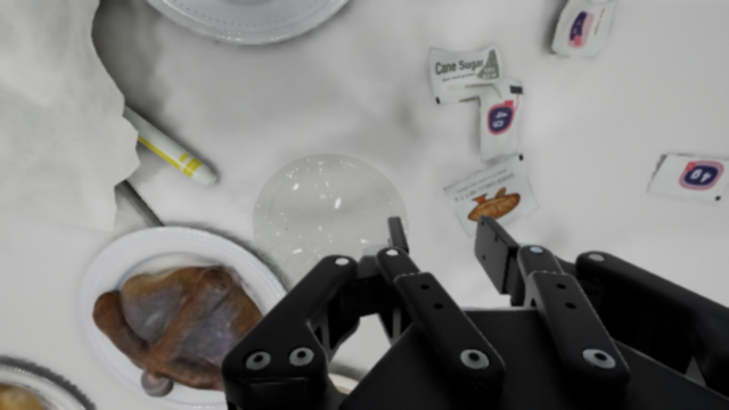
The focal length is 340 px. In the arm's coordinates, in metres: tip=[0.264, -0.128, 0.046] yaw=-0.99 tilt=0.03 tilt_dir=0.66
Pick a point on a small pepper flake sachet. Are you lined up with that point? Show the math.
Small pepper flake sachet: at (504, 186)
Spot straight below the gripper: (412, 184)
Error right in the image ~ 0.071 m
Error up in the image ~ -0.003 m
Image right, in the arm's axes = (cos(yaw), sin(yaw)) = (cos(-0.99), sin(-0.99)) = (0.549, -0.836)
Image up, in the arm's axes = (-sin(yaw), cos(yaw)) = (0.836, 0.549)
Move = error right * image right + error up * image up = 0.071 * (0.549, -0.836) + (-0.003) * (0.836, 0.549) = (0.036, -0.061) m
Target = tip + move = (0.264, -0.128) + (0.036, -0.061) = (0.300, -0.189) m
Distance to move = sqrt(0.036**2 + (-0.061)**2) = 0.071 m
Lined up (within 0.02 m)? 0.071 >= 0.02, so no
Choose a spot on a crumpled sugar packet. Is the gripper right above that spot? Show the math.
Crumpled sugar packet: at (498, 109)
Spot straight below the gripper: (412, 184)
Error right in the image ~ 0.057 m
Error up in the image ~ 0.056 m
Image right, in the arm's axes = (cos(yaw), sin(yaw)) = (cos(-0.99), sin(-0.99)) = (0.549, -0.836)
Image up, in the arm's axes = (-sin(yaw), cos(yaw)) = (0.836, 0.549)
Move = error right * image right + error up * image up = 0.057 * (0.549, -0.836) + 0.056 * (0.836, 0.549) = (0.078, -0.017) m
Target = tip + move = (0.264, -0.128) + (0.078, -0.017) = (0.342, -0.145) m
Distance to move = sqrt(0.078**2 + (-0.017)**2) = 0.080 m
Lined up (within 0.02 m)? 0.080 >= 0.02, so no
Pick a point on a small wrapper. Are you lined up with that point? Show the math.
Small wrapper: at (451, 81)
Spot straight below the gripper: (412, 184)
Error right in the image ~ 0.024 m
Error up in the image ~ 0.075 m
Image right, in the arm's axes = (cos(yaw), sin(yaw)) = (cos(-0.99), sin(-0.99)) = (0.549, -0.836)
Image up, in the arm's axes = (-sin(yaw), cos(yaw)) = (0.836, 0.549)
Move = error right * image right + error up * image up = 0.024 * (0.549, -0.836) + 0.075 * (0.836, 0.549) = (0.076, 0.021) m
Target = tip + move = (0.264, -0.128) + (0.076, 0.021) = (0.340, -0.107) m
Distance to move = sqrt(0.076**2 + 0.021**2) = 0.079 m
Lined up (within 0.02 m)? 0.079 >= 0.02, so no
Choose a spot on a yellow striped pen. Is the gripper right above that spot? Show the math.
Yellow striped pen: at (147, 136)
Spot straight below the gripper: (412, 184)
Error right in the image ~ -0.191 m
Error up in the image ~ 0.041 m
Image right, in the arm's axes = (cos(yaw), sin(yaw)) = (cos(-0.99), sin(-0.99)) = (0.549, -0.836)
Image up, in the arm's axes = (-sin(yaw), cos(yaw)) = (0.836, 0.549)
Move = error right * image right + error up * image up = -0.191 * (0.549, -0.836) + 0.041 * (0.836, 0.549) = (-0.071, 0.182) m
Target = tip + move = (0.264, -0.128) + (-0.071, 0.182) = (0.193, 0.054) m
Distance to move = sqrt((-0.071)**2 + 0.182**2) = 0.195 m
Lined up (within 0.02 m)? 0.195 >= 0.02, so no
